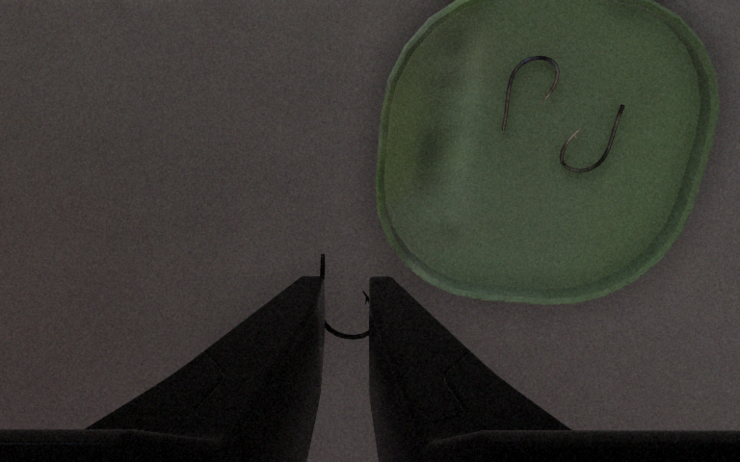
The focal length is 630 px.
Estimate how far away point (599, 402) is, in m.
0.159
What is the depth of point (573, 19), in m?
0.119
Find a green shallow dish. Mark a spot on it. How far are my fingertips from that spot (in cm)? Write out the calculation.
Where the fingertips would meet: at (342, 303), depth ≈ 11.5 cm
Green shallow dish: at (551, 247), depth ≈ 13.9 cm
Forward = object depth - fingertip depth = 13.9 - 11.5 = 2.4 cm
Right of the fingertips ≈ 4.5 cm
Down from the fingertips ≈ -1.0 cm
Straight-line distance = √(forward² + right² + down²) = √(2.4² + 4.5² + (-1.0)²) = 5.2 cm
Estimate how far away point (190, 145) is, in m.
0.133
